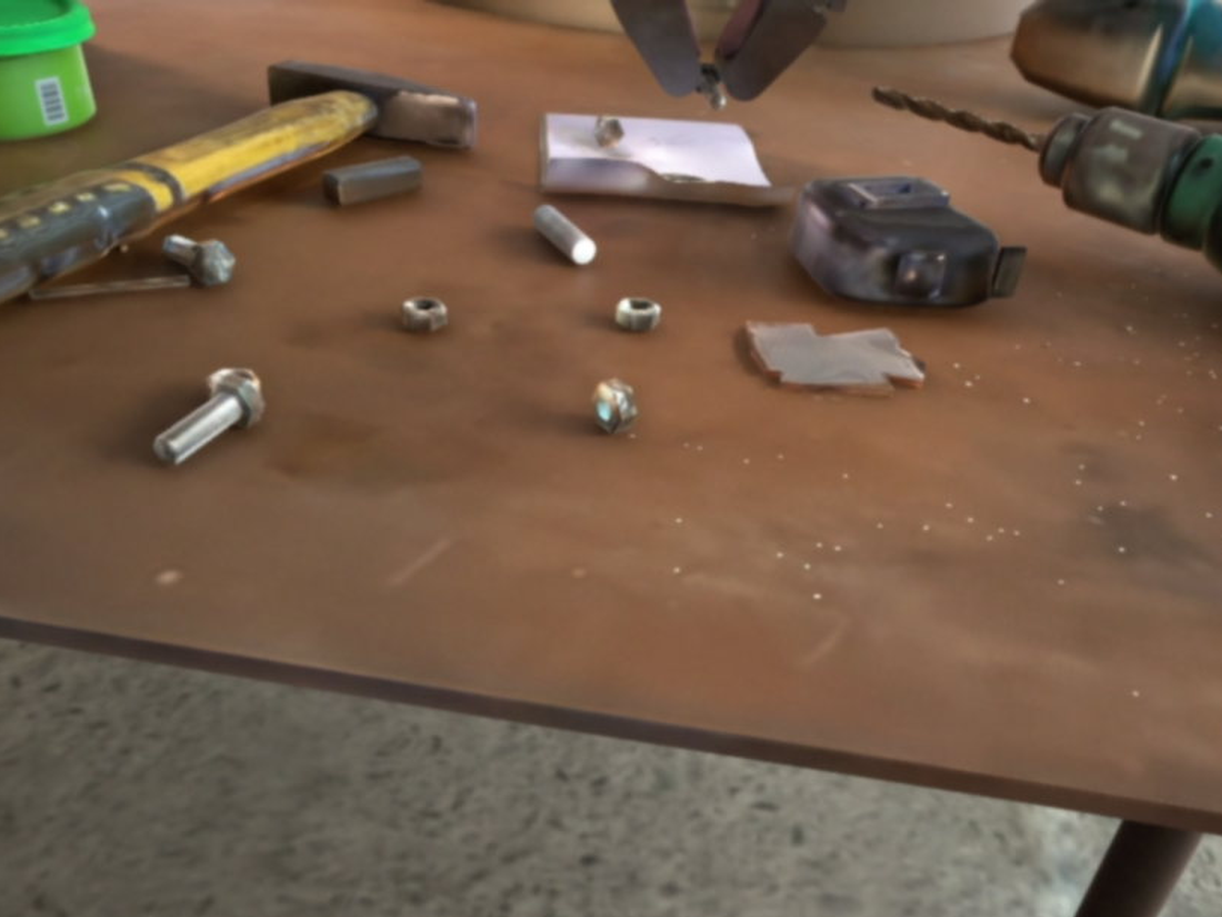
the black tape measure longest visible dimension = 3 inches
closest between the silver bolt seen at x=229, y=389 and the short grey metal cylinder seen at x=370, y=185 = The silver bolt
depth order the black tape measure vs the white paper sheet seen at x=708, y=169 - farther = The white paper sheet
